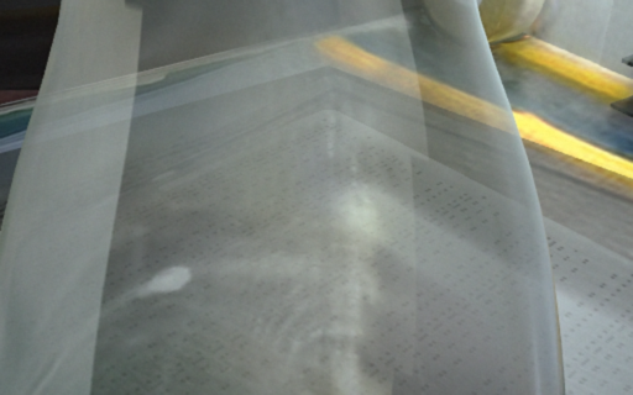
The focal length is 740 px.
Let me know whether the spot at pixel [6, 193] is farther from the camera than 22 centimetres.
Answer: Yes.
Let me know whether the spot at pixel [30, 66] is farther from the camera than 70 centimetres.
Answer: Yes.
Let me know whether the spot at pixel [16, 82] is farther from the camera than 90 centimetres.
Answer: Yes.
Let me know whether the spot at pixel [15, 58] is farther from the camera than 50 centimetres.
Answer: Yes.
Let me know whether the spot at pixel [538, 10] is farther from the camera than 200 centimetres.
Answer: No.
Let me know whether the spot at pixel [0, 35] is farther from the camera than 57 centimetres.
Answer: Yes.
